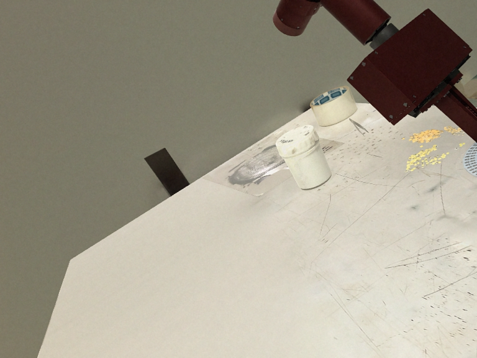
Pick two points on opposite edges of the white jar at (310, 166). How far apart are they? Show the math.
True span ~ 6.0 cm
Edges: (292, 175), (326, 159)
Span in pixels = sqrt((326 - 292)**2 + (175 - 159)**2) = 38 px
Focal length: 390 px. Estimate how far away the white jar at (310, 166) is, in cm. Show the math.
Distance from the camera = focal length * true span / span in pixels = 390 * 6.0 / 38 = 61.6 cm
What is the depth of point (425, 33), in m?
0.51
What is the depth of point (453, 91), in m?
0.49
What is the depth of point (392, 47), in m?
0.48
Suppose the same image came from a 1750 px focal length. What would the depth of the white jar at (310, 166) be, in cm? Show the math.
Distance from the camera = focal length * true span / span in pixels = 1750 * 6.0 / 38 = 276.3 cm
